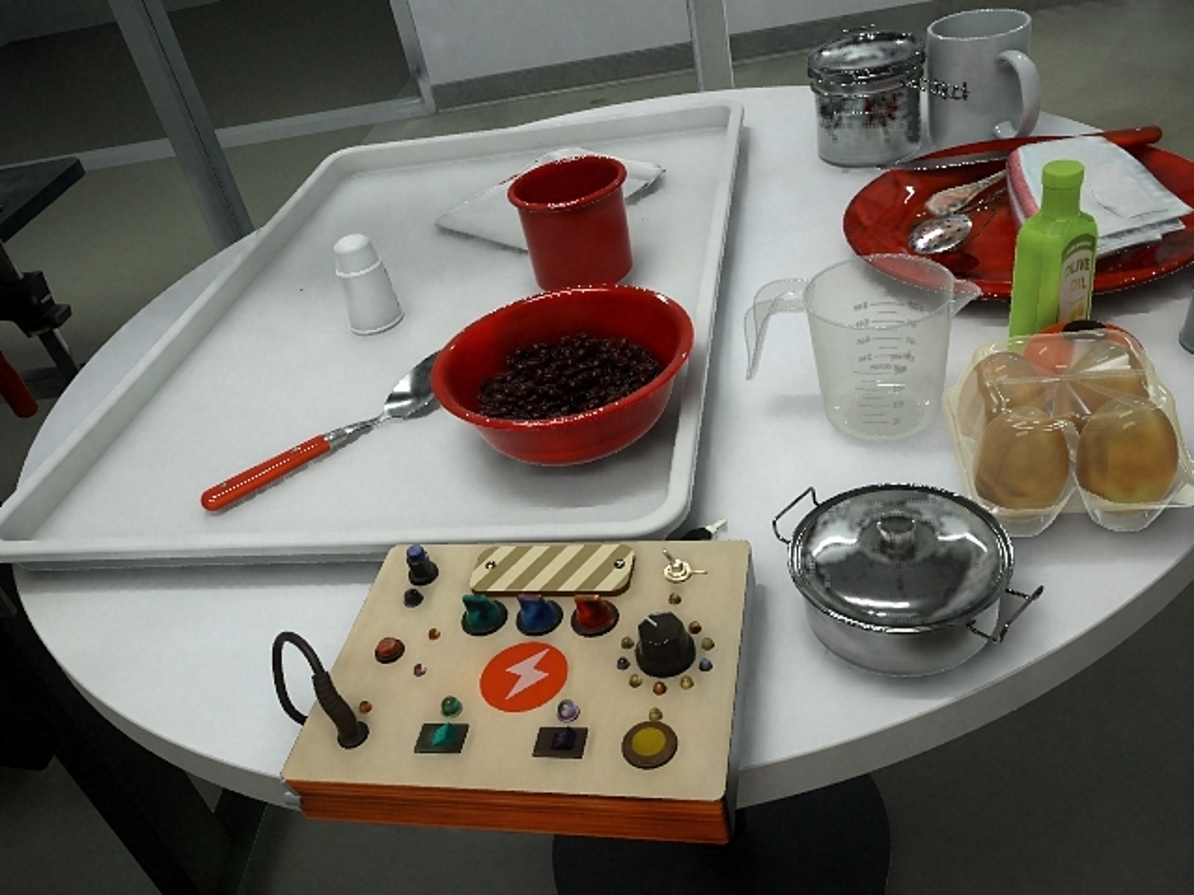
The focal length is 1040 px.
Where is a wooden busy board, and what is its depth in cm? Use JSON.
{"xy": [534, 711], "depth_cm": 45.1}
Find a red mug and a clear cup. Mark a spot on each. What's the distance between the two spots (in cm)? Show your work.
Red mug: at (588, 234), depth ≈ 77.2 cm
Clear cup: at (892, 338), depth ≈ 54.5 cm
Difference in the image plane ≈ 19.1 cm
Depth difference = 77.2 - 54.5 = 22.7 cm
Straight-line distance = √(difference in the image plane² + depth difference²) = √(19.1² + 22.7²) = 29.7 cm
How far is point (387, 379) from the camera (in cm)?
75.8
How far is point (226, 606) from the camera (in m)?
0.593
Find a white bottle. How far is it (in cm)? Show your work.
Location: (374, 312)
Opposite edges: (342, 238), (382, 333)
Apparent size = √((382 - 342)² + (333 - 238)²) = 103 px
Actual size ≈ 7.7 cm
Distance = focal length × actual size / apparent size = 1040 × 7.7 / 103 = 77.7 cm
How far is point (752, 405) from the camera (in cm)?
65.5
